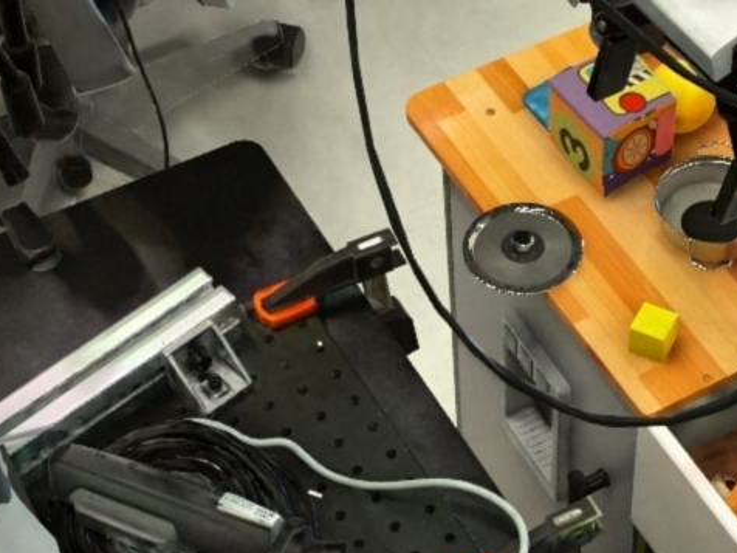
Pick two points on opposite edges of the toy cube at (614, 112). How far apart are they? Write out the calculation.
Real size ~ 10.6 cm
Edge pixels: (560, 153), (658, 79)
Apparent size = sqrt((658 - 560)**2 + (153 - 79)**2) = 123 px
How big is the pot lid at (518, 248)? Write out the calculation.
Real size ~ 9.8 cm
Edge pixels: (462, 248), (583, 248)
Apparent size = 583 - 462 = 121 px
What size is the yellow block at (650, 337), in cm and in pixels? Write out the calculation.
Real size ~ 4.1 cm
Edge pixels: (643, 357), (662, 308)
Apparent size = sqrt((662 - 643)**2 + (357 - 308)**2) = 53 px
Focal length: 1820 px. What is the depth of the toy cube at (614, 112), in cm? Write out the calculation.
Distance from the camera = focal length * real size / apparent size = 1820 * 10.6 / 123 = 156.8 cm
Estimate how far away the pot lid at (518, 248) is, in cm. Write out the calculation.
Distance from the camera = focal length * real size / apparent size = 1820 * 9.8 / 121 = 147.4 cm
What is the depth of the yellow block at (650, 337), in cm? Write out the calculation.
Distance from the camera = focal length * real size / apparent size = 1820 * 4.1 / 53 = 140.8 cm
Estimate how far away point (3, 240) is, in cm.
130.1
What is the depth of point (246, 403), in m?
1.207
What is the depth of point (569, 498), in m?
1.550
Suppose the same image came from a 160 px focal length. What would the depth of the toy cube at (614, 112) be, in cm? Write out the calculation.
Distance from the camera = focal length * real size / apparent size = 160 * 10.6 / 123 = 13.8 cm
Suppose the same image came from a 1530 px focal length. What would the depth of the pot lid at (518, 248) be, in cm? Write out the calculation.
Distance from the camera = focal length * real size / apparent size = 1530 * 9.8 / 121 = 123.9 cm
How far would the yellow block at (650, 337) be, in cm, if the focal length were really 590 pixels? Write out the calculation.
Distance from the camera = focal length * real size / apparent size = 590 * 4.1 / 53 = 45.6 cm
